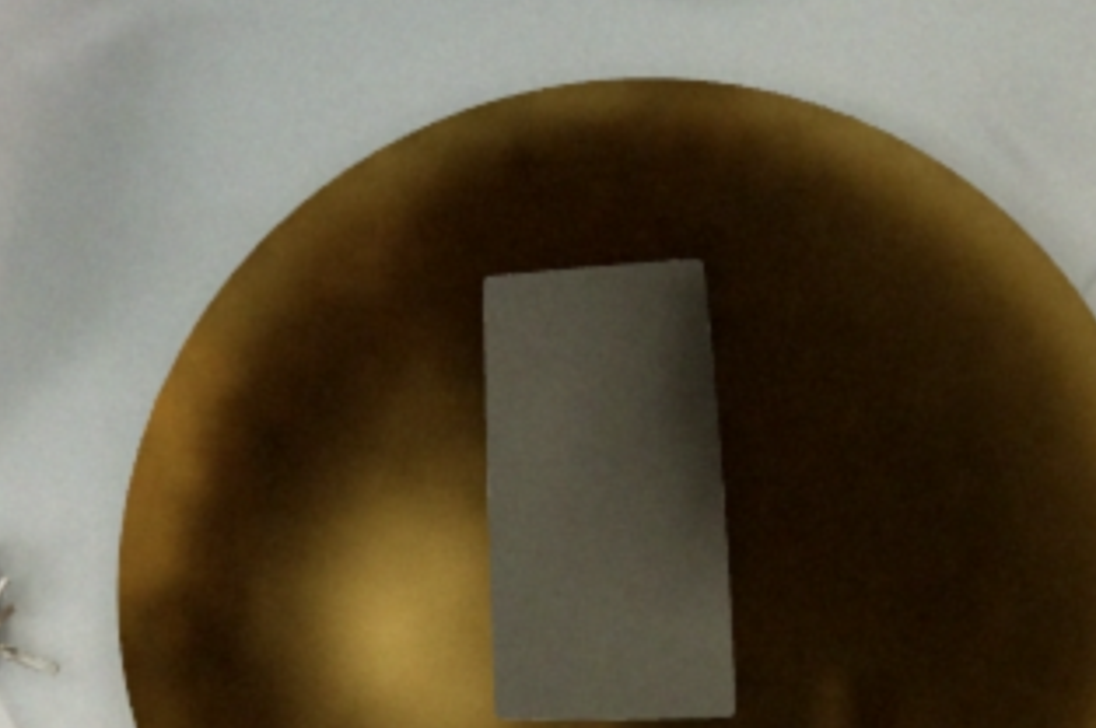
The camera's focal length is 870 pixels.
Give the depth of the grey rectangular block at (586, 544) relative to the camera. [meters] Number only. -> 0.188
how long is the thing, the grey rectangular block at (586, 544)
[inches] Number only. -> 4.1
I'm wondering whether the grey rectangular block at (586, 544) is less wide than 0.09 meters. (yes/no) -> yes
